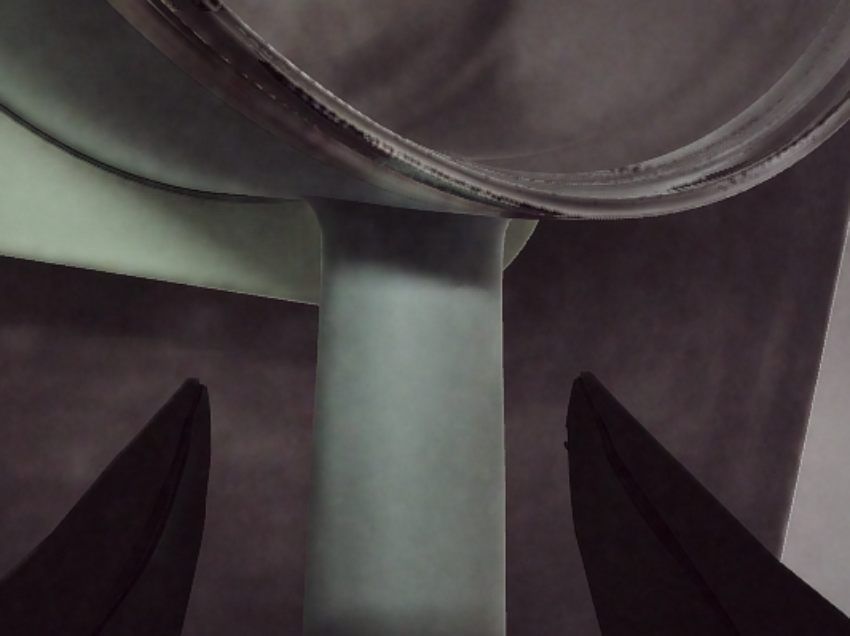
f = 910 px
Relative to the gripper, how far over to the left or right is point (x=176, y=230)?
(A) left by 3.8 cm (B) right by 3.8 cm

A

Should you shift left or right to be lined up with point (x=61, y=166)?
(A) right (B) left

B

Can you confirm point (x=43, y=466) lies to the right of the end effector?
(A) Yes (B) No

B

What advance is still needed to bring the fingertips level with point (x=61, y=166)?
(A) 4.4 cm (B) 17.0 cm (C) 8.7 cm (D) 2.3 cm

A

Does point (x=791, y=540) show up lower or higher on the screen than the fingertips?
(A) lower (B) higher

A

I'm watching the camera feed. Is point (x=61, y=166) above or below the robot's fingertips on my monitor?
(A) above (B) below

A

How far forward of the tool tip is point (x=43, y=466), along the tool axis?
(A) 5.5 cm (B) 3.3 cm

A

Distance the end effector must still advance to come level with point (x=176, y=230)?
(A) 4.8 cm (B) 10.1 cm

A

